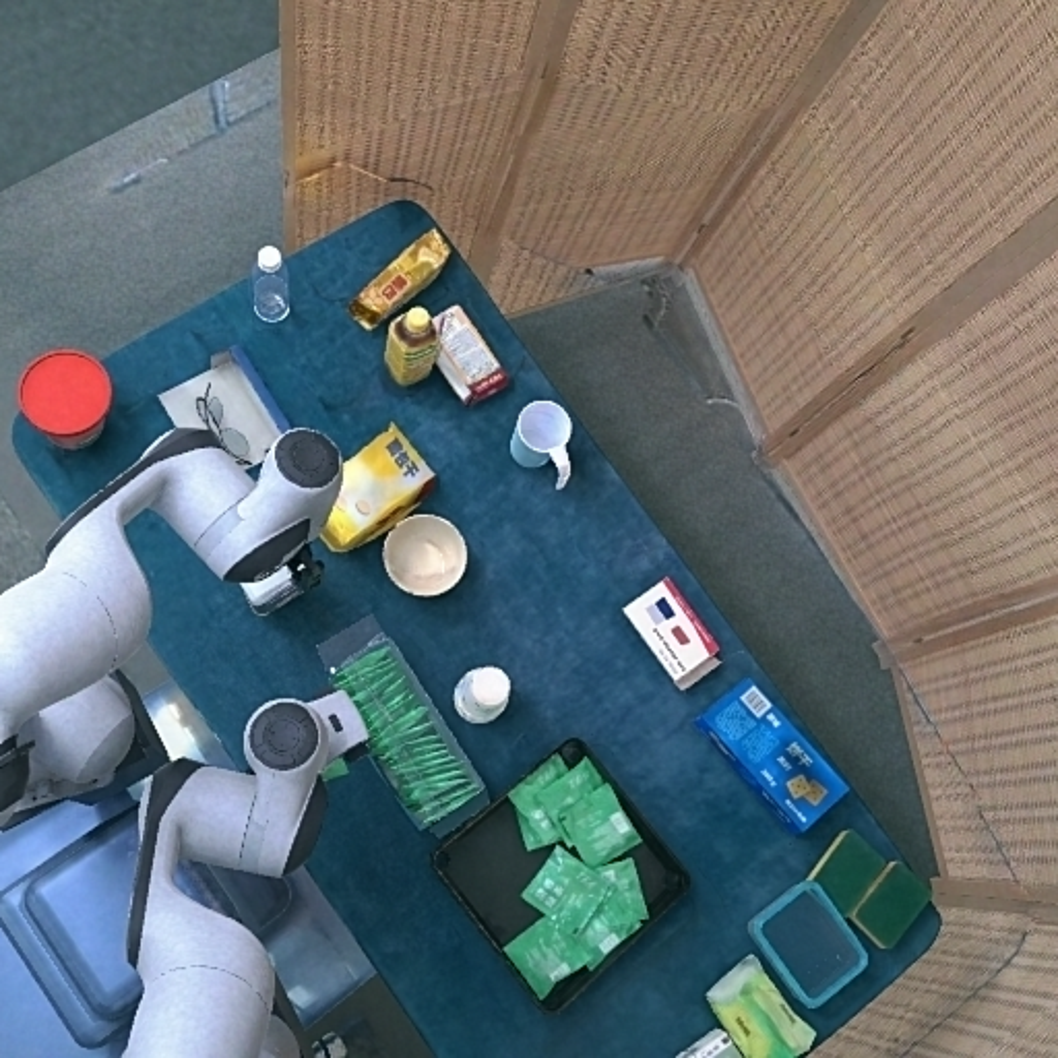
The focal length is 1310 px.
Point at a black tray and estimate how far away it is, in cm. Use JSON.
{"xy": [494, 870], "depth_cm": 181.1}
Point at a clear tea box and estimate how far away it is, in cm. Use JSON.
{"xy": [418, 755], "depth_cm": 169.2}
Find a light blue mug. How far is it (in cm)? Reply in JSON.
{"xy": [532, 428], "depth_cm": 197.7}
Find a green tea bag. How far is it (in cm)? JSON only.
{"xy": [569, 897], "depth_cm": 180.5}
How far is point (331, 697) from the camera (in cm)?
147.1
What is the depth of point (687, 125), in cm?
213.2
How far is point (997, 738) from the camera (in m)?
2.368
